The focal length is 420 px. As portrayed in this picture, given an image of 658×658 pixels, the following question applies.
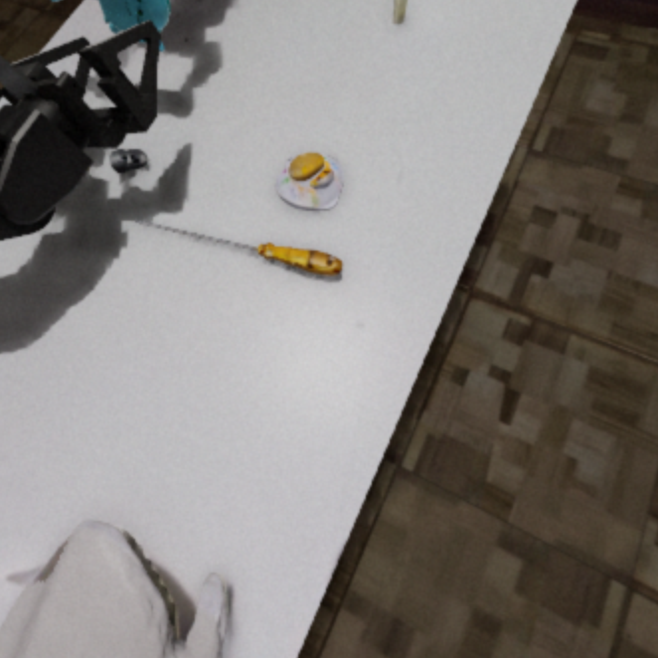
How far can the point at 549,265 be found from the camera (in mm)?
1402

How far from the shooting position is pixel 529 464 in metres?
1.241

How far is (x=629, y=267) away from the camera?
1.401 m

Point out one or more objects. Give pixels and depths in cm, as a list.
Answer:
- yellow screwdriver (305,255): 37.9 cm

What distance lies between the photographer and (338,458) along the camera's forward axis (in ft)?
1.155

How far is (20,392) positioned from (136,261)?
166 mm

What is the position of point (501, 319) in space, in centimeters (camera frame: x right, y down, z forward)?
(50.2, -4.2, 135.3)

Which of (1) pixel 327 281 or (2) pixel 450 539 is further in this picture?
(2) pixel 450 539

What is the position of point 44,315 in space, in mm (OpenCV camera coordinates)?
(-289, -16, 383)

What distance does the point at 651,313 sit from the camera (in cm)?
136.1

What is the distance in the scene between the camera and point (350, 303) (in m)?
0.389

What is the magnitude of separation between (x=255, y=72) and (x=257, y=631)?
548 mm

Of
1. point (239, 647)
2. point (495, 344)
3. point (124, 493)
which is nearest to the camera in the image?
point (239, 647)

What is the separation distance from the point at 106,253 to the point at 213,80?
0.809 ft

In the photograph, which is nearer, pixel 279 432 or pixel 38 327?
pixel 279 432

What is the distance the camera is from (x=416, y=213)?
414 mm

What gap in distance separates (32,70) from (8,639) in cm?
45.0

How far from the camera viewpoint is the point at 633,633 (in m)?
1.144
